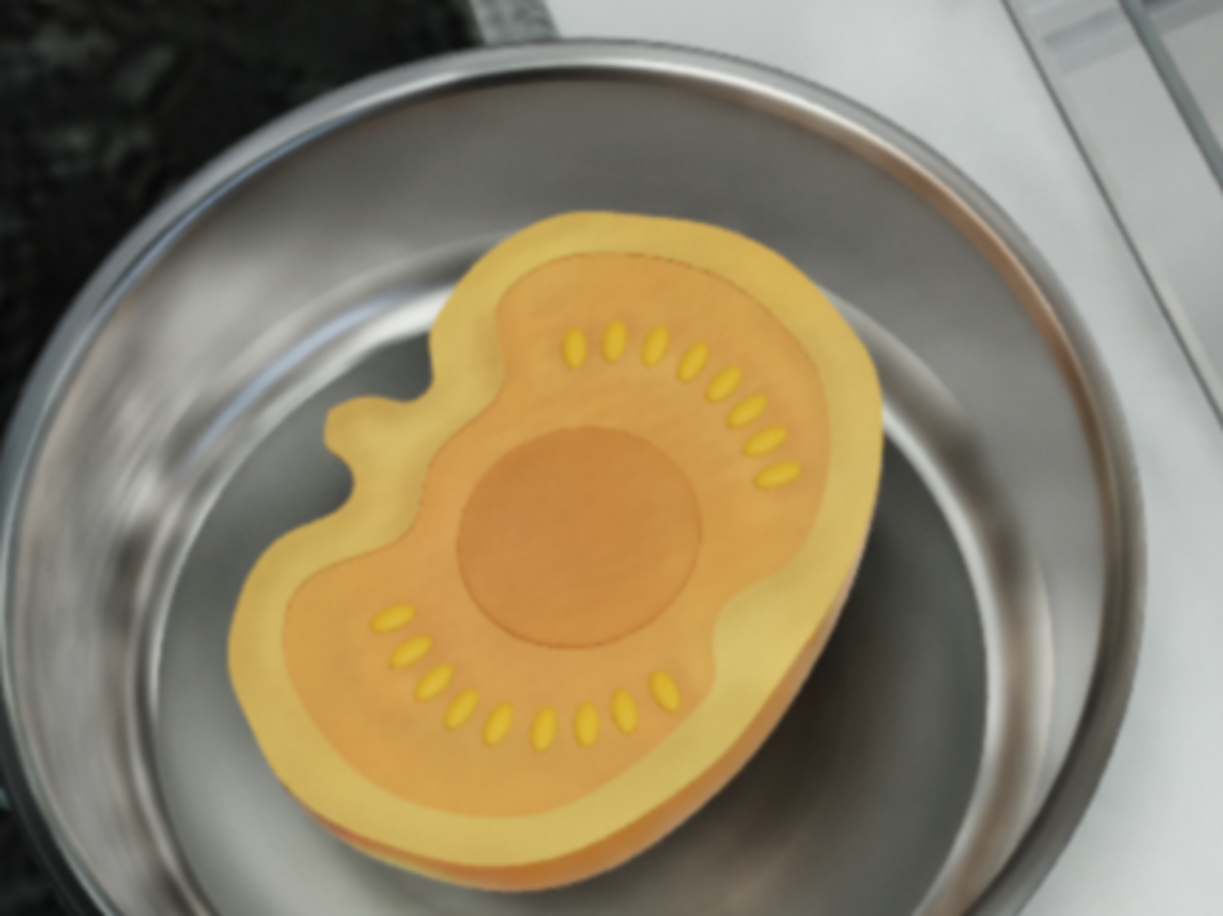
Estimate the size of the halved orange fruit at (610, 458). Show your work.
Physical span ≈ 6.2 cm
Opposite edges: (408, 870), (724, 229)
Span in the image = √((724 − 408)² + (870 − 229)²) = 715 px
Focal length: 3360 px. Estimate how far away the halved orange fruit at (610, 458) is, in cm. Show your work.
Depth = focal length × physical span ÷ span in the image = 3360 × 6.2 ÷ 715 = 29.1 cm
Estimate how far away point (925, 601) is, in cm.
30.4
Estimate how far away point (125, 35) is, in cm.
33.4
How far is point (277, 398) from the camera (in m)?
0.313
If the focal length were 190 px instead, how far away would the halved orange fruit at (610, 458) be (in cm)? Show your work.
Depth = focal length × physical span ÷ span in the image = 190 × 6.2 ÷ 715 = 1.6 cm
